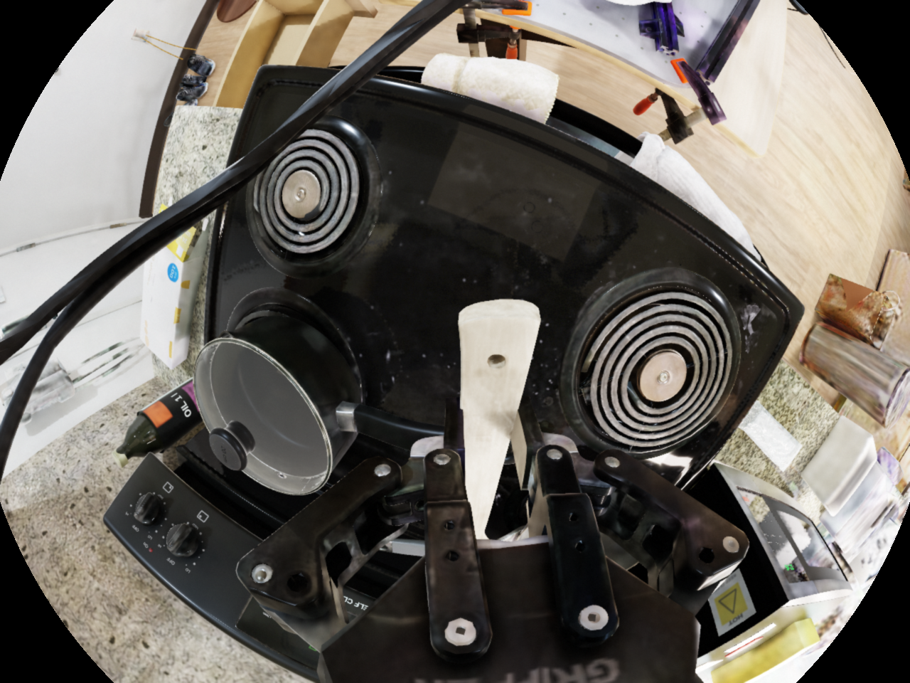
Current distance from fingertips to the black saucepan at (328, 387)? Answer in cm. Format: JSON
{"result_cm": 22.1}

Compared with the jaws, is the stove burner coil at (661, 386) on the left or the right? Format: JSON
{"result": "right"}

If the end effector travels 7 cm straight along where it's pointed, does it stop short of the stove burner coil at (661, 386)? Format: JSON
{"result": true}

